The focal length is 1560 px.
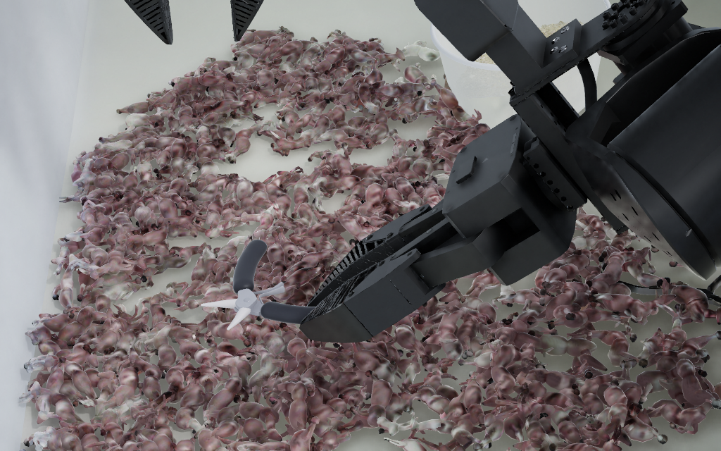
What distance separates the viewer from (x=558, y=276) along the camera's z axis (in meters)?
1.069

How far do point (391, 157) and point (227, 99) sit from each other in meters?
0.168

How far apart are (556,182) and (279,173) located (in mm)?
447

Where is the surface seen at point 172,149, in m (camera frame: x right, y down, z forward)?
(-0.153, -0.062, 1.271)

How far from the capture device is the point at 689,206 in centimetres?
68.4

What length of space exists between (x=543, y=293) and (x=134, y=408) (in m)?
0.286

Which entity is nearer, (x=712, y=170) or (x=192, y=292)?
(x=712, y=170)

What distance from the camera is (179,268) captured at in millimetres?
1177

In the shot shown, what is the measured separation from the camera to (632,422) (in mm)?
971

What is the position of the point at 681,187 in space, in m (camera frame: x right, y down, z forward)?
(0.141, -0.017, 0.684)

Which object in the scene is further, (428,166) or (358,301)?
(428,166)

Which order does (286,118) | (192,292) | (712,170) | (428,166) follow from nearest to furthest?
(712,170), (192,292), (428,166), (286,118)

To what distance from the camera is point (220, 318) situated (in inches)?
43.78

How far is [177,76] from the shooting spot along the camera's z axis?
1351 millimetres

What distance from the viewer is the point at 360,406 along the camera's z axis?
1.015 m

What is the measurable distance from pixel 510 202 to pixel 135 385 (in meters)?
0.365

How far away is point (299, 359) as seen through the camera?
105.0 cm
